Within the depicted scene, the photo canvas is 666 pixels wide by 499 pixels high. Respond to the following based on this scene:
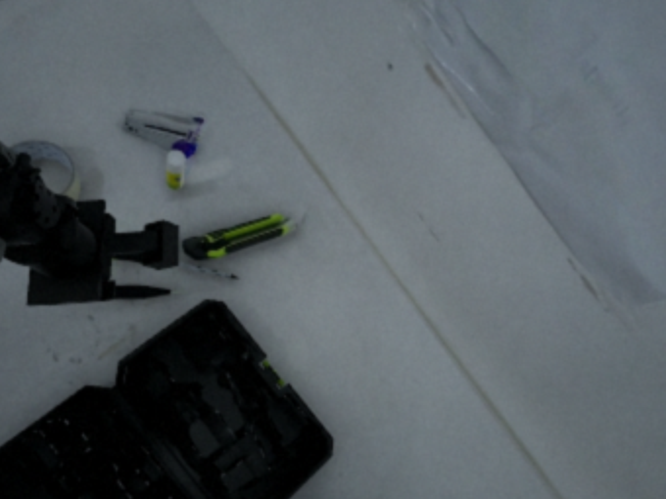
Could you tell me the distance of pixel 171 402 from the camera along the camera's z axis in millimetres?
730

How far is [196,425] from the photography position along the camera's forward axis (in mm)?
712

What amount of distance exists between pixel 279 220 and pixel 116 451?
34.4cm

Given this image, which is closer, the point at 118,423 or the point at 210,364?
the point at 118,423

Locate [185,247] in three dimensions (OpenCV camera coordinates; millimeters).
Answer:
(-190, -3, 782)

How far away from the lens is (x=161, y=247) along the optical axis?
22.86 inches

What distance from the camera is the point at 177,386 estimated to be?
73.7cm

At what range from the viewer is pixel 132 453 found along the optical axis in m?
0.696

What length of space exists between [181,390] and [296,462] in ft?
0.551

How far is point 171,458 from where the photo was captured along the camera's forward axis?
68.8 centimetres

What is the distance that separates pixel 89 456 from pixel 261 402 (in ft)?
0.647

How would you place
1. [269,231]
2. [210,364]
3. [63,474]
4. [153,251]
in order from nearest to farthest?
[153,251], [63,474], [210,364], [269,231]

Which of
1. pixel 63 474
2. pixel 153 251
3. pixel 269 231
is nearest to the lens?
pixel 153 251

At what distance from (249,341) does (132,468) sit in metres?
0.190

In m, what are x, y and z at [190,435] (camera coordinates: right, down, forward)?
(-0.164, 0.217, 0.707)

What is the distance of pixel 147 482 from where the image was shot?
698 mm

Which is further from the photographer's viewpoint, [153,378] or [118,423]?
[153,378]

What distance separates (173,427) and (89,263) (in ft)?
0.800

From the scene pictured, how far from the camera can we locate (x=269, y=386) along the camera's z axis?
0.740 meters

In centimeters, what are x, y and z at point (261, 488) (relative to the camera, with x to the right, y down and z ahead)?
(-8.4, 28.6, 72.0)

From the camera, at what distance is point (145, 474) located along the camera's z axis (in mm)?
700

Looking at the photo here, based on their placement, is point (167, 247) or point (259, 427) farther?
point (259, 427)

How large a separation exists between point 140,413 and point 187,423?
0.195 feet
